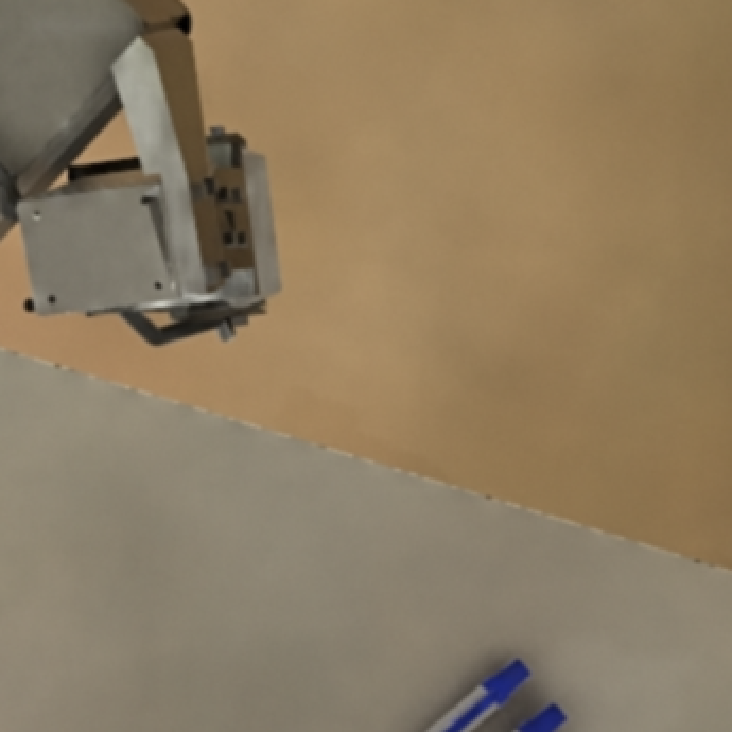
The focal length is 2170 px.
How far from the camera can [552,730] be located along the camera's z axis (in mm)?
620

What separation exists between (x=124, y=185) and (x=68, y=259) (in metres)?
0.018

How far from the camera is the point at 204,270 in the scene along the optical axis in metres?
0.412

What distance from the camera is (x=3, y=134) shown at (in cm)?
42.2

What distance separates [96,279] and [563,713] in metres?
0.258

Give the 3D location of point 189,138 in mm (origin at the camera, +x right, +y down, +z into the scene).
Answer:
(-34, -44, 415)

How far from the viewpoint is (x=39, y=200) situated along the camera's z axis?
41.4 centimetres

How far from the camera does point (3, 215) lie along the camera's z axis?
0.430 metres

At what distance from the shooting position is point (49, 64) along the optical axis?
0.417m

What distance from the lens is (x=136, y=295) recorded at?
1.359 feet

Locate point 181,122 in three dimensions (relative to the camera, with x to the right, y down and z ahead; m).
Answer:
(-0.035, -0.047, 0.412)

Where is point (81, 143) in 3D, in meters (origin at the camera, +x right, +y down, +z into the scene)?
(-0.059, -0.046, 0.448)

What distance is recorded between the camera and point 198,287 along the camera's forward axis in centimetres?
41.2

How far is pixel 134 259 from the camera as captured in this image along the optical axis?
41.3 cm
